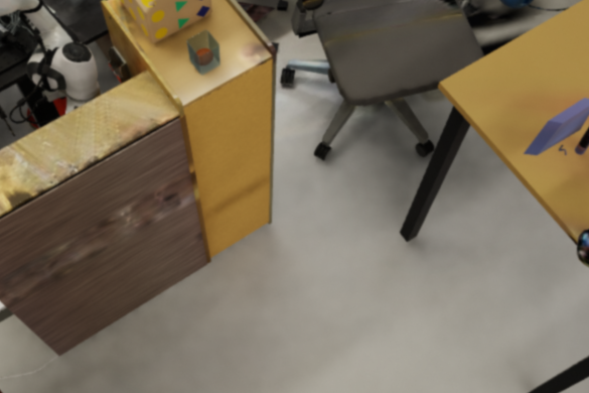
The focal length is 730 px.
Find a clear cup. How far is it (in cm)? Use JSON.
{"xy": [205, 40], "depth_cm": 177.5}
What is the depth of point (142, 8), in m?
1.72
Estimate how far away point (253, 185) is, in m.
2.36
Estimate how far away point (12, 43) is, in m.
2.15
